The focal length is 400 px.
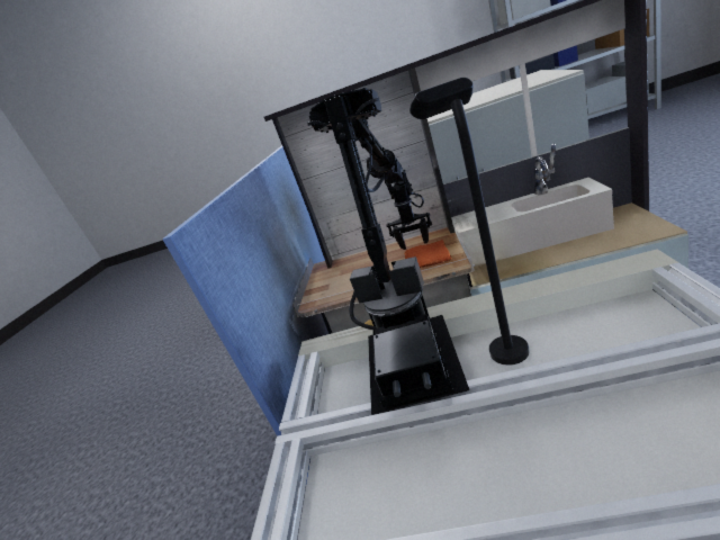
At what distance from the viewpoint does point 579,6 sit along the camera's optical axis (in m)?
0.793

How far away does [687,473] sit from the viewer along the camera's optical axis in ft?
1.344

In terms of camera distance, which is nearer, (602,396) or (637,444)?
(637,444)

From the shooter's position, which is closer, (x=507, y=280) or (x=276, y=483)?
(x=276, y=483)

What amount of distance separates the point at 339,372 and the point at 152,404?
140.0 cm

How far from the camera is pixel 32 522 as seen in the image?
53.28 inches

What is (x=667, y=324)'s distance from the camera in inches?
23.11

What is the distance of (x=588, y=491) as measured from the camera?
0.425m

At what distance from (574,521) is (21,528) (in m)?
1.774

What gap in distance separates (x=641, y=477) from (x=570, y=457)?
0.067 meters

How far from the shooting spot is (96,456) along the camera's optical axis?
1559 millimetres

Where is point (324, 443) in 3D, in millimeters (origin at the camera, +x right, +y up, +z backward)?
(-52, -253, -582)

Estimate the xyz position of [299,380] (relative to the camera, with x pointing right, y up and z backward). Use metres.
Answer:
(-0.105, -0.193, -0.697)

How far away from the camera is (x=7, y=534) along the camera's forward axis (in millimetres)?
1340

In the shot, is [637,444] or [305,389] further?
[305,389]

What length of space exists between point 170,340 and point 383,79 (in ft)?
6.500

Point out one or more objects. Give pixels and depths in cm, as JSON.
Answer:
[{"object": "orange cloth", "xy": [432, 250], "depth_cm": 93.7}]

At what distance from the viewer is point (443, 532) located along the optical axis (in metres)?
0.396
